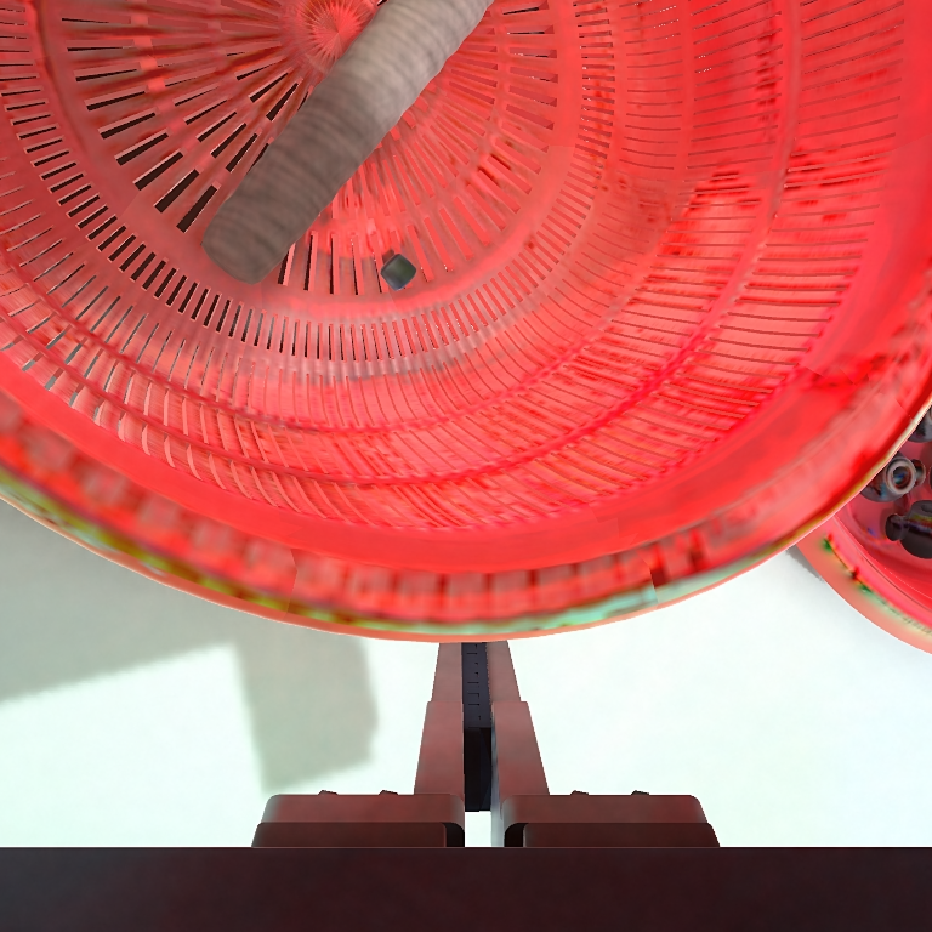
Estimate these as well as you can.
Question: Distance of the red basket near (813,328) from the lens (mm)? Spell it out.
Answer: Two hundred eight millimetres

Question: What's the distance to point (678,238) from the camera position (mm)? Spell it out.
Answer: Two hundred forty-nine millimetres

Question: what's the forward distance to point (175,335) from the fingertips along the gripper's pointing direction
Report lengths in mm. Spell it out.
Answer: Thirteen millimetres

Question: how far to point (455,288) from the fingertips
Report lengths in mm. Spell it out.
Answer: Eighty-five millimetres

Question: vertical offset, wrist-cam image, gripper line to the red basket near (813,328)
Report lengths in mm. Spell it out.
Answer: Sixty-seven millimetres up

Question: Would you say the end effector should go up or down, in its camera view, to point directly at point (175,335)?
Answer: Up

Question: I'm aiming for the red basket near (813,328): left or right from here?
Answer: Right

